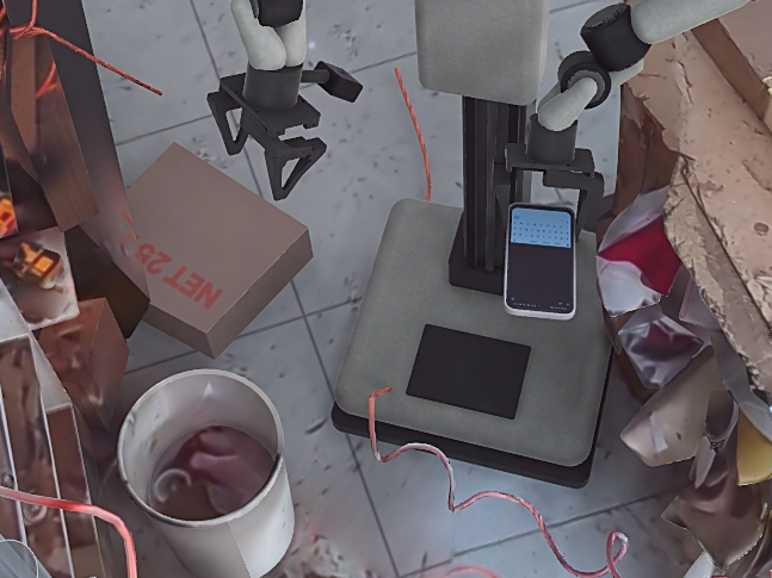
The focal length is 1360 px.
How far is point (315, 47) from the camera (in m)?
3.228
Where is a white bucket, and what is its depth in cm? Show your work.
Location: (193, 427)
Opposite edges: (125, 489), (286, 467)
Apparent size = √((286 - 125)² + (489 - 467)²) = 162 px
True size ≈ 27.3 cm
Depth = focal length × true size / apparent size = 1360 × 27.3 / 162 = 229.2 cm
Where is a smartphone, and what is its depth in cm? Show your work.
Location: (548, 240)
Opposite edges: (504, 260), (575, 260)
Apparent size = 575 - 504 = 71 px
True size ≈ 8.4 cm
Depth = focal length × true size / apparent size = 1360 × 8.4 / 71 = 160.9 cm
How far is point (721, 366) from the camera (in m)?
2.025
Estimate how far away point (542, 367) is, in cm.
246.5
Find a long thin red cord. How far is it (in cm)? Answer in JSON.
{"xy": [612, 565], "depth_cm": 176.8}
